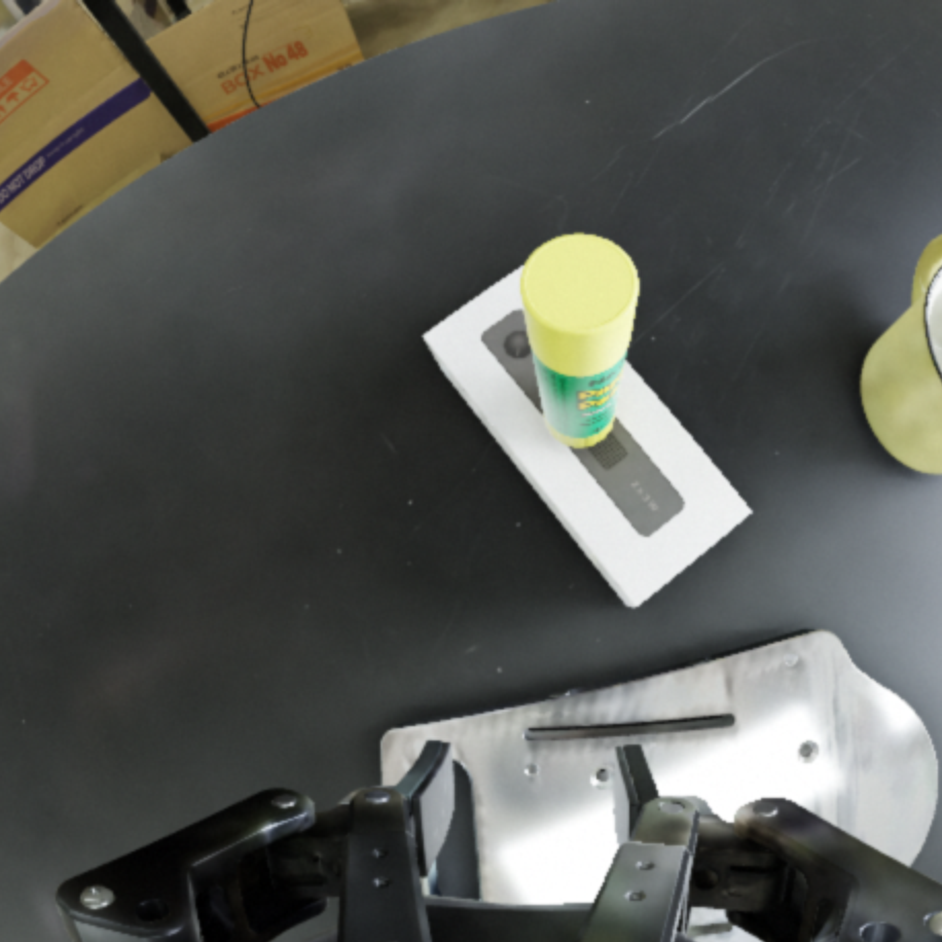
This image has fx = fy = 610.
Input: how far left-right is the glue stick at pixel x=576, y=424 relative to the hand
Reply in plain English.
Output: Compared with the fingertips, the glue stick at pixel x=576, y=424 sits off to the side by 1.3 cm right.
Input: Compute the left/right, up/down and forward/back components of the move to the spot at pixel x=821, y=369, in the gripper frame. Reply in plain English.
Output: In the end effector's own frame, reaching the spot at pixel x=821, y=369 takes a move of 15.0 cm right, 15.2 cm up and 14.5 cm forward.
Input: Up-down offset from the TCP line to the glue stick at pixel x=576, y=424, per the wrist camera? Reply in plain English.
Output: In the wrist view, the vertical jog that puts the tool tip in line with the glue stick at pixel x=576, y=424 is 10.5 cm up.
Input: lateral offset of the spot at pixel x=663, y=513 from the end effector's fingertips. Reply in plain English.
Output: To line the gripper up with the spot at pixel x=663, y=513, it needs to move 5.0 cm right.
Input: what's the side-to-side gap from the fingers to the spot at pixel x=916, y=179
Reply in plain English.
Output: Relative to the jaws, the side-to-side position of the spot at pixel x=916, y=179 is 25.2 cm right.
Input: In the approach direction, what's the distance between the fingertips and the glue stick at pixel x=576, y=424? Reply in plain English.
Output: Along the gripper's pointing direction, the glue stick at pixel x=576, y=424 lies ahead of the fingertips by 6.2 cm.
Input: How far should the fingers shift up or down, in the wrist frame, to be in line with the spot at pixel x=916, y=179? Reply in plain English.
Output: To line the gripper up with the spot at pixel x=916, y=179 in its own frame, it must move 30.1 cm up.
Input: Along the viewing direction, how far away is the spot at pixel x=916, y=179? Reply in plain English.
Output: The z-distance from the camera to the spot at pixel x=916, y=179 is 32.8 cm.
